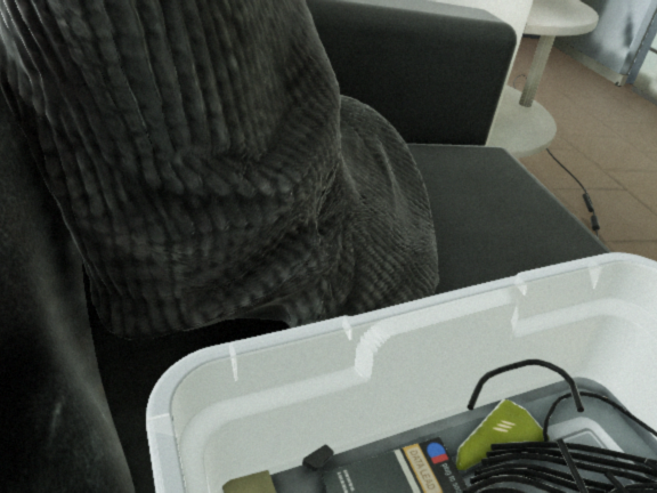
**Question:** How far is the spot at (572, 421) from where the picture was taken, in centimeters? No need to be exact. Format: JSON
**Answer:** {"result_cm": 46}

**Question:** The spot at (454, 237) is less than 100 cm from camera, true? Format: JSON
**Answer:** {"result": true}

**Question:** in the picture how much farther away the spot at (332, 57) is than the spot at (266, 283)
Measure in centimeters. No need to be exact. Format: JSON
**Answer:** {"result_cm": 44}

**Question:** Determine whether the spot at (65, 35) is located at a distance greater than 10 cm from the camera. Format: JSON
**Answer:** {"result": true}

